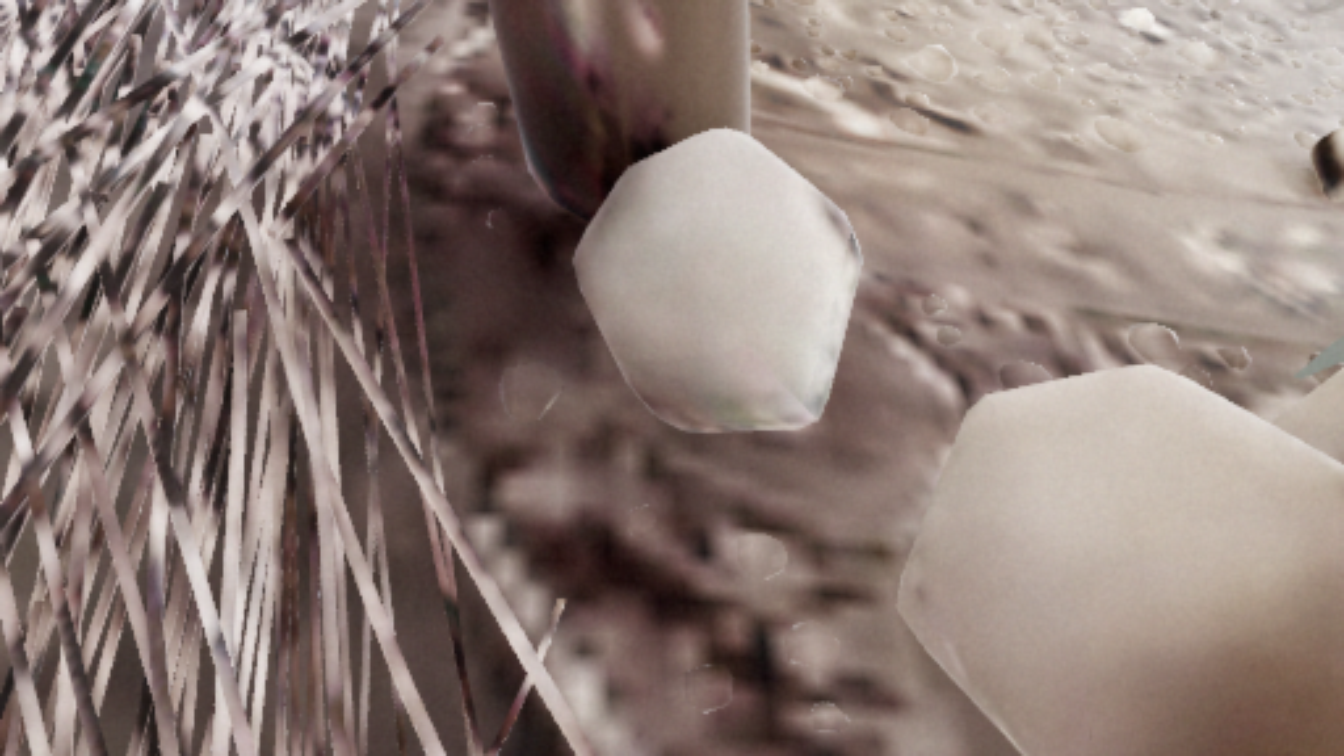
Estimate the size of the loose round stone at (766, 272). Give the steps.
Physical size ~ 6.0 cm
Edges: (609, 351), (852, 229)
Size in the image = sqrt((852 - 609)**2 + (351 - 229)**2) = 272 px
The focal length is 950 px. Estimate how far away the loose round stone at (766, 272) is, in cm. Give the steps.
Distance from the camera = focal length * physical size / size in the image = 950 * 6.0 / 272 = 21.0 cm
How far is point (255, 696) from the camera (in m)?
0.17
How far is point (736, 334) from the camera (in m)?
0.19
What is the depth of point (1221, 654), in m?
0.15
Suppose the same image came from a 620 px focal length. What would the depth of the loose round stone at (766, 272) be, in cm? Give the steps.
Distance from the camera = focal length * physical size / size in the image = 620 * 6.0 / 272 = 13.7 cm
